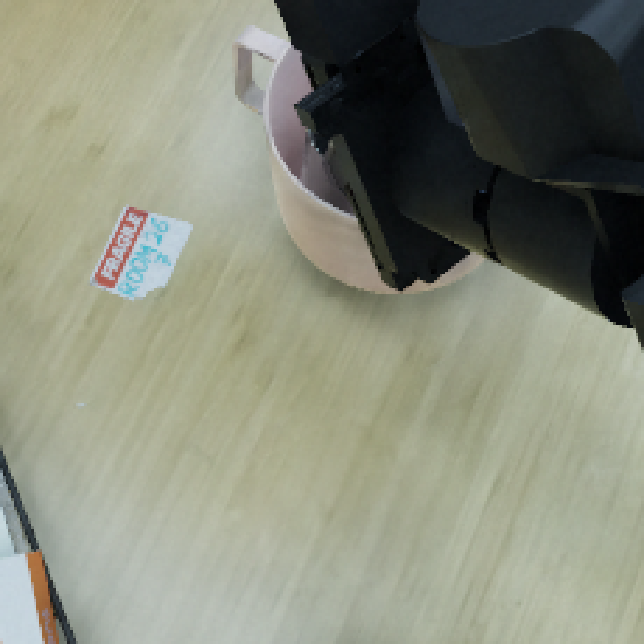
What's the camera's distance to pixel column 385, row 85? 17.8 inches.
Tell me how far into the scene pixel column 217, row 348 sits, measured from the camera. 25.0 inches.
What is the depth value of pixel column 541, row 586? 23.0 inches.
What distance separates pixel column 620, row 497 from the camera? 23.7 inches.
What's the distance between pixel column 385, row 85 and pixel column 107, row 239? 9.9 inches.
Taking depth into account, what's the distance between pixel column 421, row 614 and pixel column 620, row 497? 4.3 inches.
